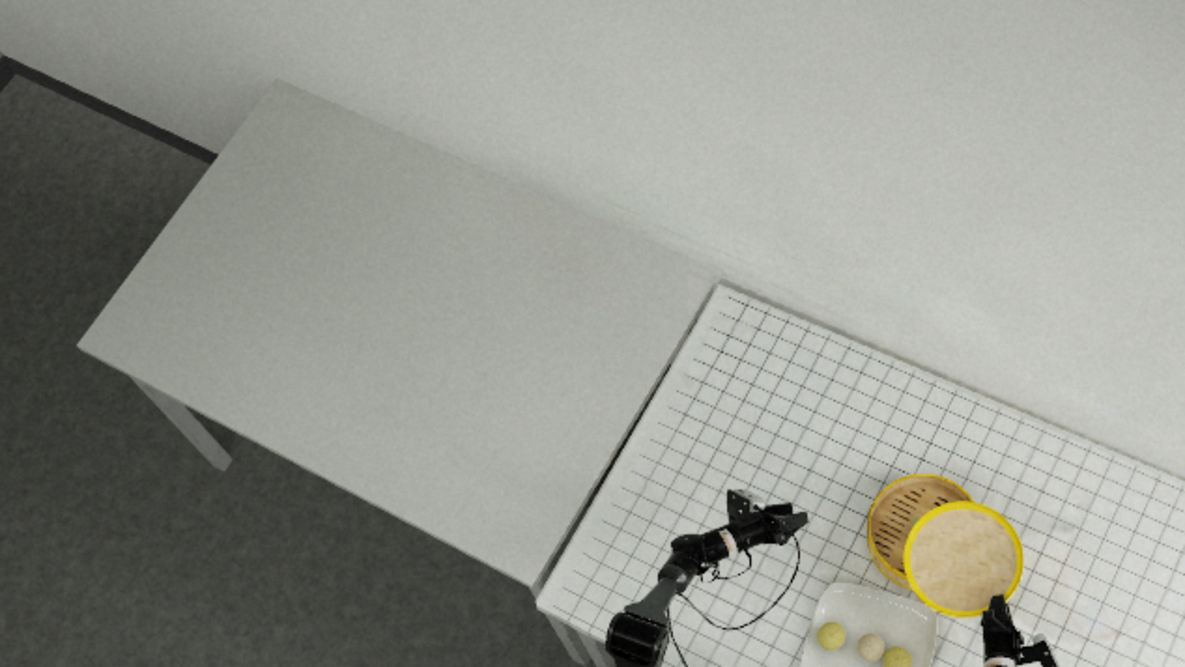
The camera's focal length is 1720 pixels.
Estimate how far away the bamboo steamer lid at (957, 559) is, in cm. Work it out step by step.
Physical size ≈ 22.1 cm
Edges: (902, 559), (1024, 559)
Size in pixels = 1024 − 902 = 122 px
Distance = focal length × physical size ÷ size in pixels = 1720 × 22.1 ÷ 122 = 311.6 cm
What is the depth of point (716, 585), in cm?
337.8
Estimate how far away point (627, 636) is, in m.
2.90
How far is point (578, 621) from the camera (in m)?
3.38
